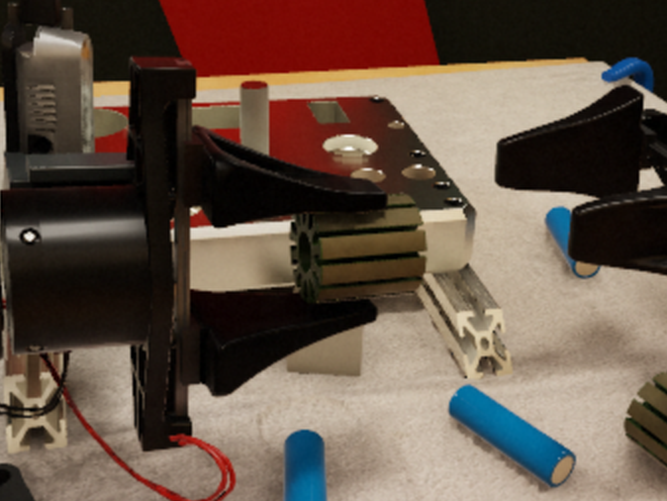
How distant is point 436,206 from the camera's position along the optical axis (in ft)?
1.878

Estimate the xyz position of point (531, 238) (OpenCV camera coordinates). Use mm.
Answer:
(128, -8, 685)

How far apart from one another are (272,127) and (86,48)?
0.250m

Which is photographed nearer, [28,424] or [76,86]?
[76,86]

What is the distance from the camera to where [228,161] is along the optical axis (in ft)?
1.176

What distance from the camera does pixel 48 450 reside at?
1.571ft

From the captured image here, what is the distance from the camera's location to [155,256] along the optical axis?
1.172 feet

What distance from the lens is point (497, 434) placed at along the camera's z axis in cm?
47.8

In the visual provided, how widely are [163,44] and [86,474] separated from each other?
0.880 m

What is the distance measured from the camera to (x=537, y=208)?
0.727 m

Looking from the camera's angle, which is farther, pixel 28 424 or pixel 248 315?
pixel 28 424

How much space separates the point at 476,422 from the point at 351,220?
0.465ft

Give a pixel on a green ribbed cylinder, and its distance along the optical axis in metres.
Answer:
(367,246), 0.396 metres

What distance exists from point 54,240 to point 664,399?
274 mm

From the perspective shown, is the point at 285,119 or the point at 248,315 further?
the point at 285,119

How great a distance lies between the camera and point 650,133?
476 mm

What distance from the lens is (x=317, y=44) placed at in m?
1.325

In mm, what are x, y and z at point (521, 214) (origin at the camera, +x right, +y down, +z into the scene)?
(128, -24, 717)
